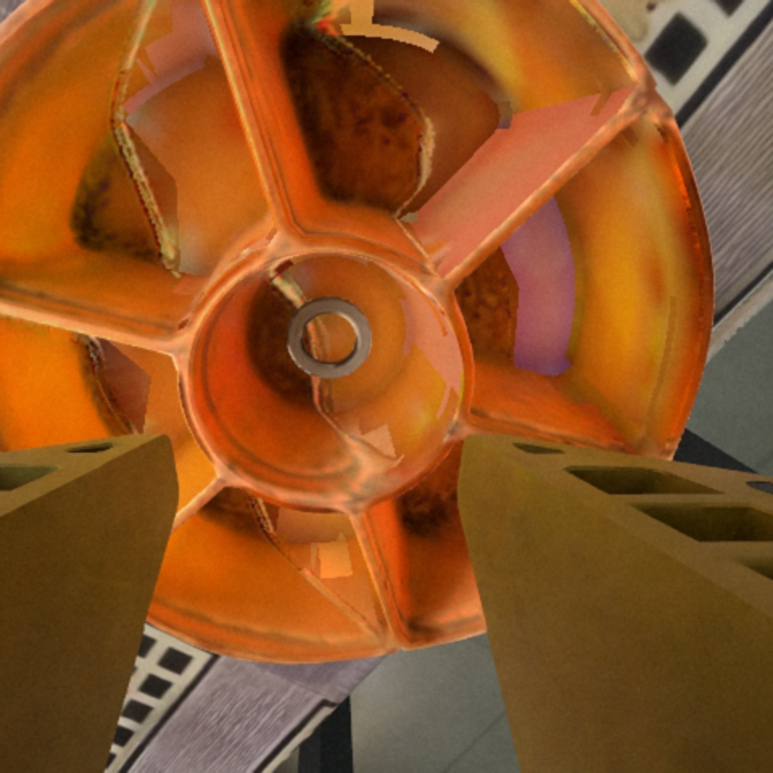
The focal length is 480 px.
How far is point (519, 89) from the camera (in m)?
0.134
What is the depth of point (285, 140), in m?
0.122
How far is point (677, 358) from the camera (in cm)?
12.8
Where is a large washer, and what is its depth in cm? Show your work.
Location: (363, 340)
Opposite edges: (287, 337), (371, 337)
Span in the image = 371 - 287 = 84 px
True span: about 3.0 cm
Depth = focal length * true span / span in the image = 480 * 3.0 / 84 = 17.1 cm
